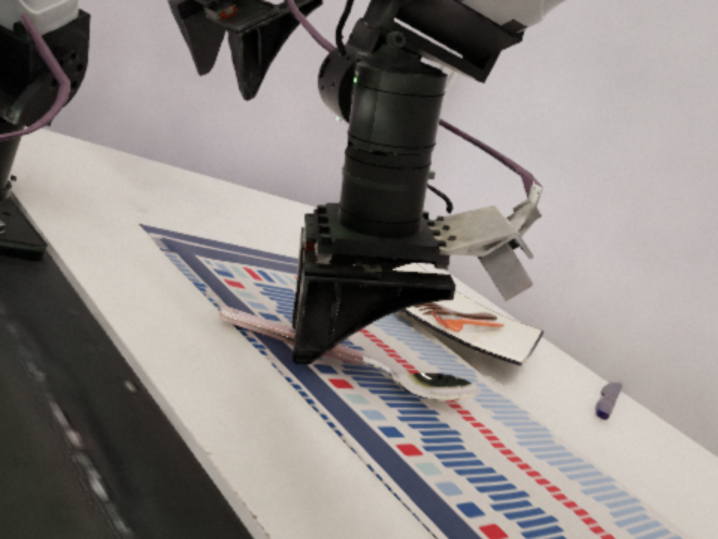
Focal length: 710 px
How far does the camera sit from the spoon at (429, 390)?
56.4 centimeters
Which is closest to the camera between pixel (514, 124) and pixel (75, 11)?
pixel (75, 11)
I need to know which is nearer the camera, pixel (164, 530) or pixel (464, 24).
pixel (164, 530)
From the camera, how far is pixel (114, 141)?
92.3 centimeters
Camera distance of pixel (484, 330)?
82.3 centimeters
